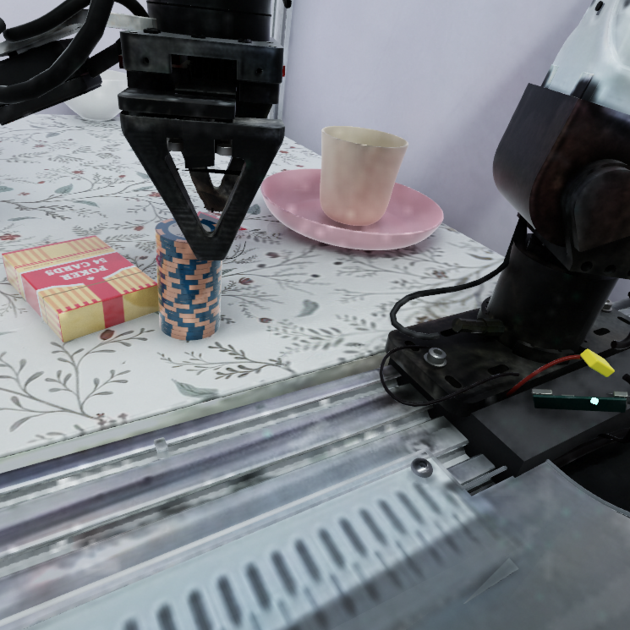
[INFO] the pink plate at pixel column 282, row 195 depth estimate: 53.7 centimeters.
[INFO] estimated depth of the cream cup at pixel column 358, row 189: 47.1 centimeters.
[INFO] sensor-to-point at column 205, row 481 distance: 21.5 centimeters.
[INFO] point-to-point distance the pink plate at pixel column 282, row 195–the point at column 203, row 324: 27.7 centimeters.
